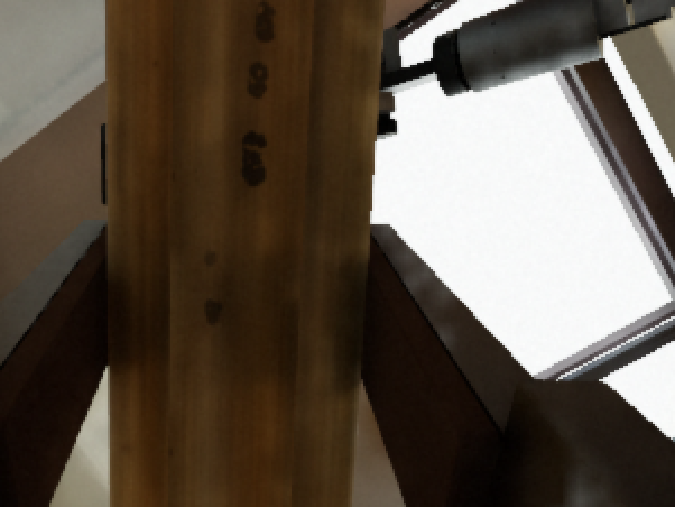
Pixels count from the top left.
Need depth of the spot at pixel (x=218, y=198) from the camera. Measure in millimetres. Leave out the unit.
63
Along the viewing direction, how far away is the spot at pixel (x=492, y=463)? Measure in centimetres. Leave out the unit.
4.3
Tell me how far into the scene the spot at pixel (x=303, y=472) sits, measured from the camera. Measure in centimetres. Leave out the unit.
7.2
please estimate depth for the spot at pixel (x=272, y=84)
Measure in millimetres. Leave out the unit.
63
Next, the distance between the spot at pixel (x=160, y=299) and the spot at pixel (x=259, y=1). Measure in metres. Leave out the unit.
0.039
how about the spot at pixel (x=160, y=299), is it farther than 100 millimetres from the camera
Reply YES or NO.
NO
